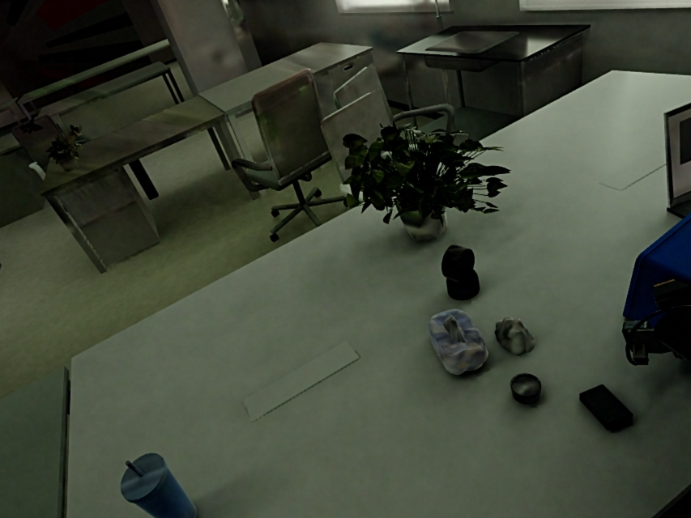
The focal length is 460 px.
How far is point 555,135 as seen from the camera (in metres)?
1.770

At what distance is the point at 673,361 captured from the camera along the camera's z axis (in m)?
0.922

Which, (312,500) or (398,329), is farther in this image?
(398,329)

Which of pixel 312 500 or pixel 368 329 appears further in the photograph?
pixel 368 329

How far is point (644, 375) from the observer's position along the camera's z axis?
91.4 centimetres

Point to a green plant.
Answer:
(424, 217)

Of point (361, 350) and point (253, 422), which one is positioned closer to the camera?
point (253, 422)

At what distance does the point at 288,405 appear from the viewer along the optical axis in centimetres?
107.7

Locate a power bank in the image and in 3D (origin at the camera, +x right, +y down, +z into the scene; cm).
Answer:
[612, 405], at (48.4, 26.8, 86.0)

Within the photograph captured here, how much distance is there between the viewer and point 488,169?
4.209ft

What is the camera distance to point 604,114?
5.897 ft

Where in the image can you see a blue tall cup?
(145, 490)

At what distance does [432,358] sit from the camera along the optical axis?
1.076 metres

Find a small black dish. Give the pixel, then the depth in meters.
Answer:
(528, 386), 0.933 meters

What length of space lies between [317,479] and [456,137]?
2.216 m

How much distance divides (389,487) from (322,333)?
0.464 metres

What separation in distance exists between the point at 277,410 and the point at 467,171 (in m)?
0.775

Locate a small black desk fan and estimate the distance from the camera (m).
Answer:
(458, 271), 1.145 m

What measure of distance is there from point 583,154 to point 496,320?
33.03 inches

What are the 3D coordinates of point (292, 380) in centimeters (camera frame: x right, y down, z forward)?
(-13.1, 30.1, 113.2)

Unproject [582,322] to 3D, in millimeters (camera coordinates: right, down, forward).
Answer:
(526, 142, 1051)

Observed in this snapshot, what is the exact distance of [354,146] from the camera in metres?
1.368
